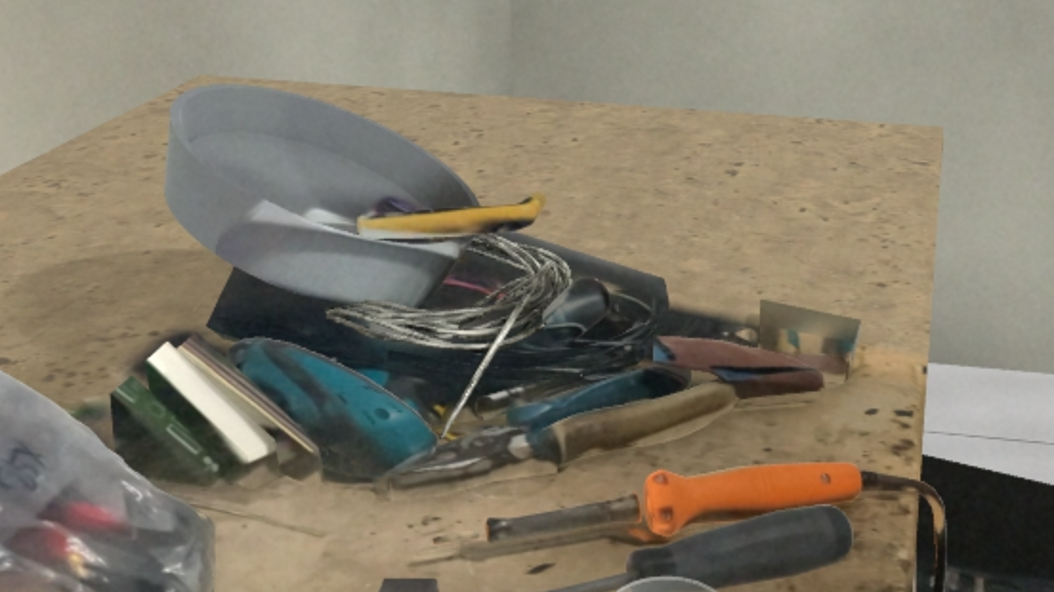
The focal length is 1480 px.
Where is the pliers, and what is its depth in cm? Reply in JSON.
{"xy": [552, 422], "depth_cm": 78.9}
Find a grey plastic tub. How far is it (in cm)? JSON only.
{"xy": [409, 224], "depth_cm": 78.7}
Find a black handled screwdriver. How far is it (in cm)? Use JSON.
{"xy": [778, 554], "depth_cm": 66.2}
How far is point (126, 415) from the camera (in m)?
0.732
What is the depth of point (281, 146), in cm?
90.0
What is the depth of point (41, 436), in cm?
65.8
